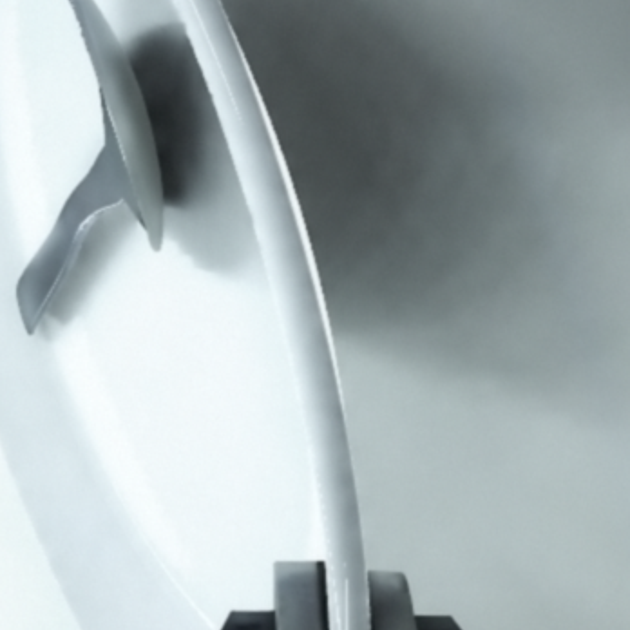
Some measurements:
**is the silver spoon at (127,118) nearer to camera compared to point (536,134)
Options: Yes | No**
Yes

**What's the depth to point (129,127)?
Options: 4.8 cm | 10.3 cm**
10.3 cm

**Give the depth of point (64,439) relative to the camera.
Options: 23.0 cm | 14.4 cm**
23.0 cm

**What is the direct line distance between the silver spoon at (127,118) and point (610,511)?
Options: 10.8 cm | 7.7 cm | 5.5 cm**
10.8 cm

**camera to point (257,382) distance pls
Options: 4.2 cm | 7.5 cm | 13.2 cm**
13.2 cm

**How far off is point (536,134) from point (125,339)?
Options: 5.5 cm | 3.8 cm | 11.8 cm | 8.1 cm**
8.1 cm

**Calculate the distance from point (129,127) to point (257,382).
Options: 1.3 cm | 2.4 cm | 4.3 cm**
4.3 cm

